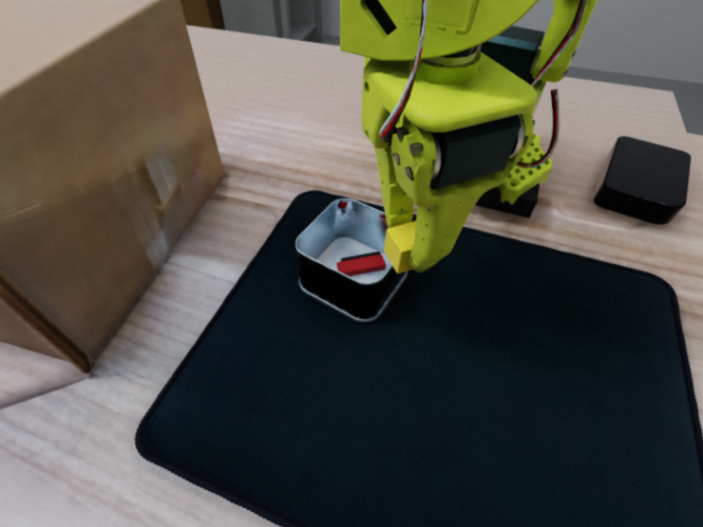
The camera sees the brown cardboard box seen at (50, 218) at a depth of 8.0in.
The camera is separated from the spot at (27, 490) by 8.2in.
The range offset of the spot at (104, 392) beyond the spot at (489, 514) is 1.4in.
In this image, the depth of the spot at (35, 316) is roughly 8.0in.
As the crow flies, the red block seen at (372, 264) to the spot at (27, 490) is 9.2in.
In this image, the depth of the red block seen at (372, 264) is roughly 11.6in.
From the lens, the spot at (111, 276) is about 10.1in away.
